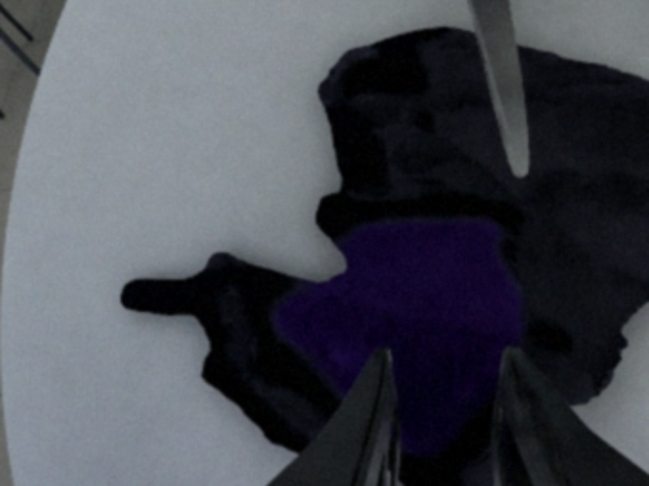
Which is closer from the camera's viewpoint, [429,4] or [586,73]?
[586,73]

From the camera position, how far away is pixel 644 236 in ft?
0.392

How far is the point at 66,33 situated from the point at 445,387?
0.913ft

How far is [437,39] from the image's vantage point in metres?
0.160

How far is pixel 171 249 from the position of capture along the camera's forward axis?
0.560 feet

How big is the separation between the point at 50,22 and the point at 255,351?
183.1cm

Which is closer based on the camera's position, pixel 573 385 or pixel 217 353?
pixel 573 385

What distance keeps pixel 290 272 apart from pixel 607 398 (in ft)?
0.388

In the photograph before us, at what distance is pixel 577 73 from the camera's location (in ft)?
0.477

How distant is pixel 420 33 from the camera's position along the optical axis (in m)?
0.163

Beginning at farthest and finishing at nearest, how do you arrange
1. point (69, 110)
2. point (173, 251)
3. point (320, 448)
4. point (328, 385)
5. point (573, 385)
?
point (69, 110), point (173, 251), point (328, 385), point (573, 385), point (320, 448)

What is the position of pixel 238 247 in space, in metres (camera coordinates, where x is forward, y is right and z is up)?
(0.165, -0.032, -0.002)

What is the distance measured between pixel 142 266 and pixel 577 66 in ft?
0.627

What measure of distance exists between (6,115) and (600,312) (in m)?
1.747

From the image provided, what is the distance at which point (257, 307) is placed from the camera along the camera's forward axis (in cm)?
14.9

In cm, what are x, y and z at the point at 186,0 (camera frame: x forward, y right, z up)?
(20.8, -8.0, 12.4)

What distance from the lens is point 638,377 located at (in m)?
0.121

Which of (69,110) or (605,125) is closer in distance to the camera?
(605,125)

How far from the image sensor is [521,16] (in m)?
0.165

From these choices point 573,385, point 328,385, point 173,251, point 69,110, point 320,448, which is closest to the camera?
point 320,448

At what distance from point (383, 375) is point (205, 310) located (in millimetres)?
83

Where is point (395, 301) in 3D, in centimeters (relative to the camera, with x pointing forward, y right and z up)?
(13.4, 2.1, -1.8)

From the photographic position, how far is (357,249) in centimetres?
14.6
